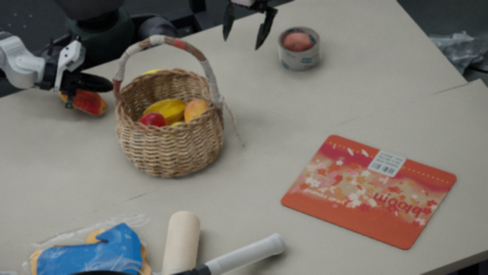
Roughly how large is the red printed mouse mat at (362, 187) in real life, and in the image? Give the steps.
Real size ≈ 26.5 cm
Edge pixels: (305, 166), (433, 214)
Size in the image = √((433 - 305)² + (214 - 166)²) = 137 px
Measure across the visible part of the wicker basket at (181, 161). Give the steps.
Real size ≈ 27.5 cm
Edge pixels: (135, 42), (196, 171)
Size in the image = √((196 - 135)² + (171 - 42)²) = 143 px
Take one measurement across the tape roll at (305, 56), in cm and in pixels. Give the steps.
Real size ≈ 8.3 cm
Edge pixels: (279, 50), (320, 47)
Size in the image = √((320 - 279)² + (50 - 47)²) = 41 px
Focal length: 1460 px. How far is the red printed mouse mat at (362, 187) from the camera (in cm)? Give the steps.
Distance = focal length · real size / size in the image = 1460 · 26.5 / 137 = 282.4 cm
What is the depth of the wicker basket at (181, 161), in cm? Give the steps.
Distance = focal length · real size / size in the image = 1460 · 27.5 / 143 = 280.8 cm
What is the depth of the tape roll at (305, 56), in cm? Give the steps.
Distance = focal length · real size / size in the image = 1460 · 8.3 / 41 = 295.6 cm
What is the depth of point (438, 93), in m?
2.866
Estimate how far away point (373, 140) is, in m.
2.787
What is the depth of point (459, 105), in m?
2.837
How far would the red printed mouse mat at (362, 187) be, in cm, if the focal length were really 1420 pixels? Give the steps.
Distance = focal length · real size / size in the image = 1420 · 26.5 / 137 = 274.7 cm
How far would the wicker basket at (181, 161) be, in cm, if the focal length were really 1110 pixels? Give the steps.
Distance = focal length · real size / size in the image = 1110 · 27.5 / 143 = 213.5 cm
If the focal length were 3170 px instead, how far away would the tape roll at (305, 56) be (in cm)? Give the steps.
Distance = focal length · real size / size in the image = 3170 · 8.3 / 41 = 641.7 cm
